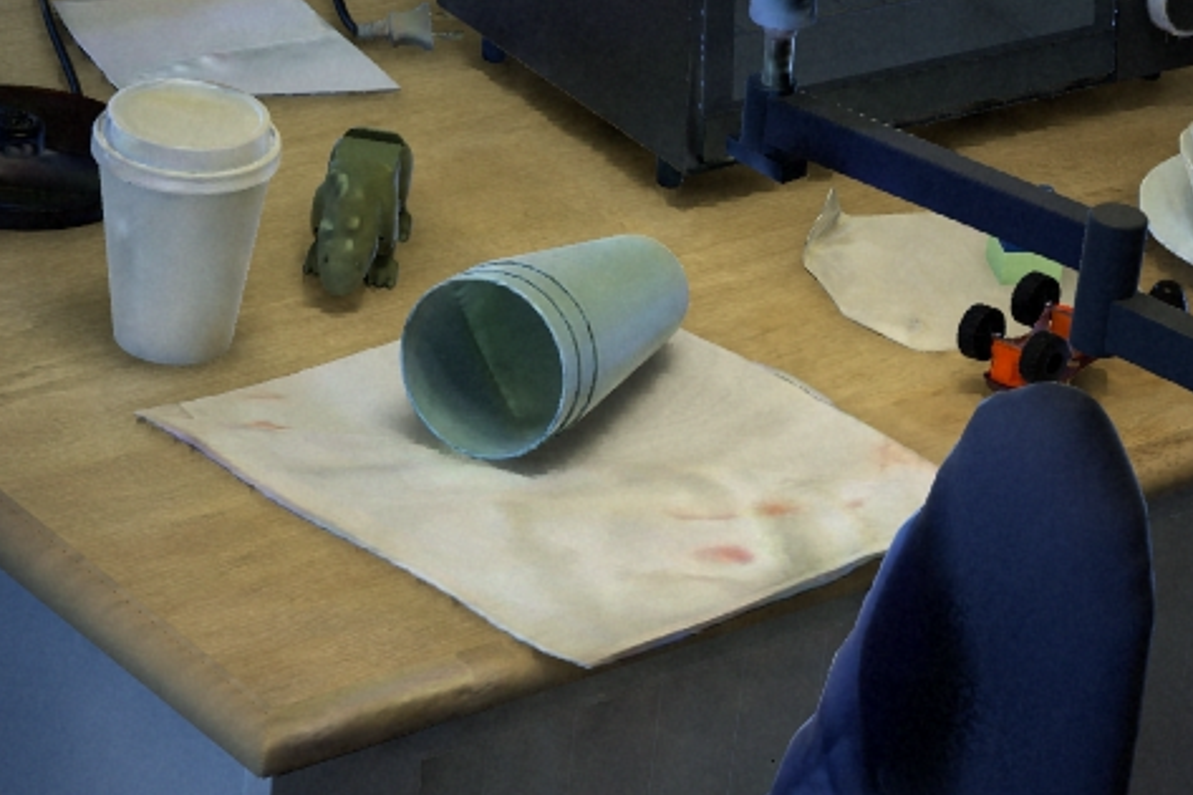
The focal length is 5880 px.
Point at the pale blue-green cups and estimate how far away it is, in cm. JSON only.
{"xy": [510, 362], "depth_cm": 282.5}
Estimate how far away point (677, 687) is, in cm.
274.3
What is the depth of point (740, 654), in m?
2.748
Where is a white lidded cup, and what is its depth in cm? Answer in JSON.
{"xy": [213, 238], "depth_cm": 278.2}
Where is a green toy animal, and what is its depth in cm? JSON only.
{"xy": [351, 203], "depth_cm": 288.9}
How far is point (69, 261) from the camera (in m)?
2.907
